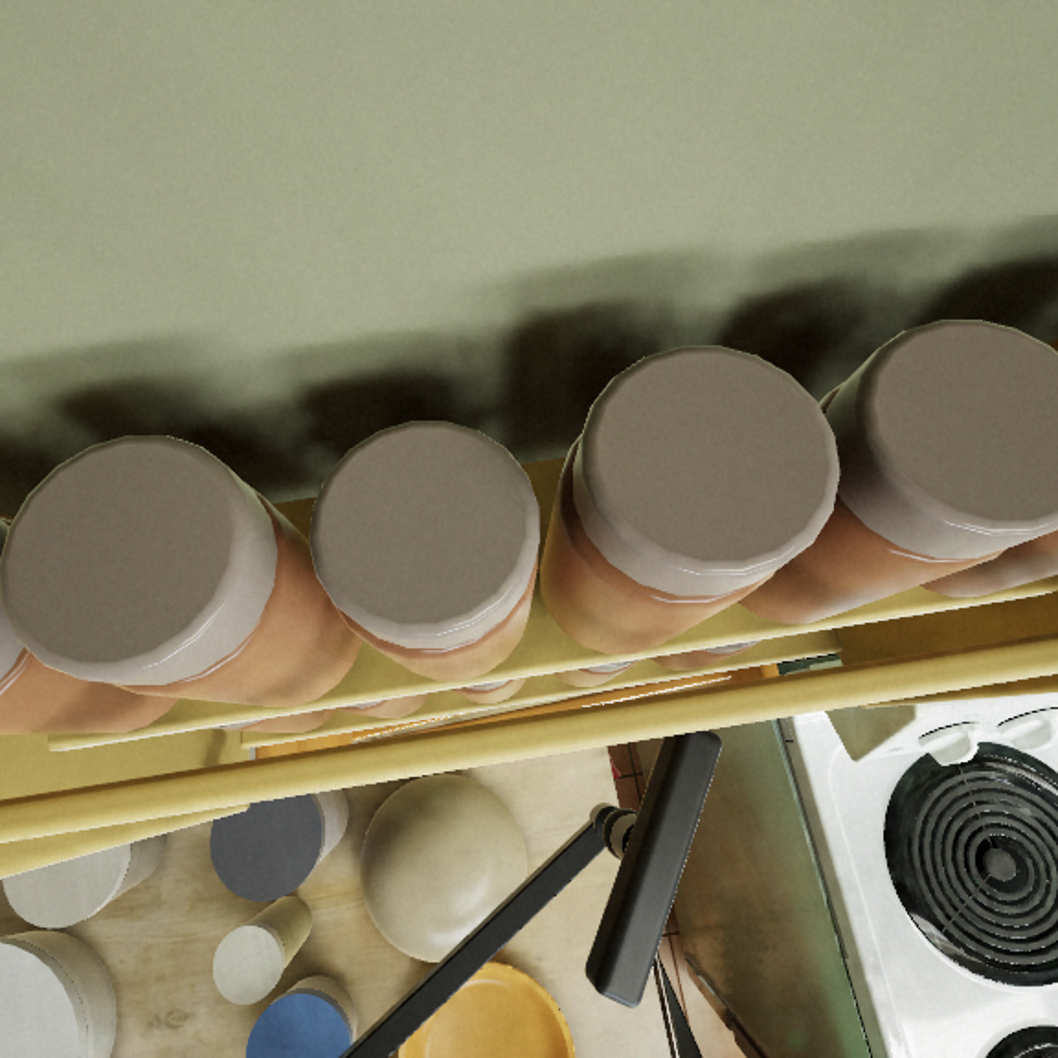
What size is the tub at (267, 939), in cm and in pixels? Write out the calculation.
Real span ≈ 13.0 cm
Edge pixels: (226, 997), (292, 896)
Span in the image = √((292 − 226)² + (997 − 896)²) = 121 px
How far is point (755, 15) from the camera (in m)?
0.076
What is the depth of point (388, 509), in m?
0.111
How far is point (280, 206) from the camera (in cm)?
9.2
